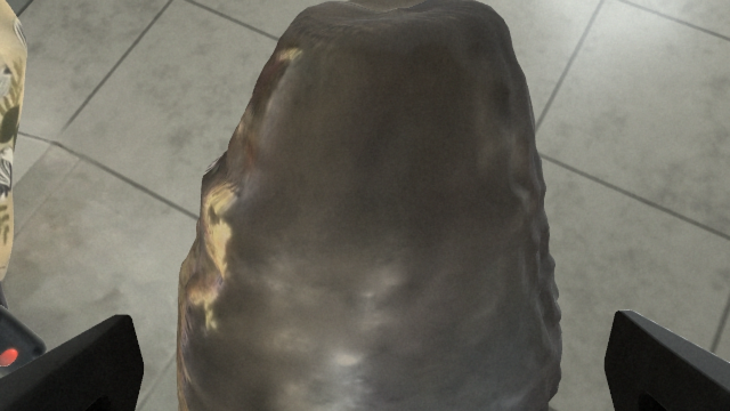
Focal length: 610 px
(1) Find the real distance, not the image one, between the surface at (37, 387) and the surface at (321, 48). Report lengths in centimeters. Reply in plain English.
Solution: The vector from the surface at (37, 387) to the surface at (321, 48) has a length of 6 cm.
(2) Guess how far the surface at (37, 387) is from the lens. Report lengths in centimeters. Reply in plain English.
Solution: From the look of it, the surface at (37, 387) is 8 cm from the camera.
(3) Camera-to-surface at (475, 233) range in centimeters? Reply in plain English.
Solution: Looking through the camera, the surface at (475, 233) is about 9 cm away.
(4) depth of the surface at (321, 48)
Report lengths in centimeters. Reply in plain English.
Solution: The depth of the surface at (321, 48) is 10 cm.
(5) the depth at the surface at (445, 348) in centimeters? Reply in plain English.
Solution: In this image, the depth of the surface at (445, 348) is roughly 10 cm.
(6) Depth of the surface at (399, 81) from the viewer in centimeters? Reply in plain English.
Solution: From where the picture was taken, the surface at (399, 81) is about 9 cm away.
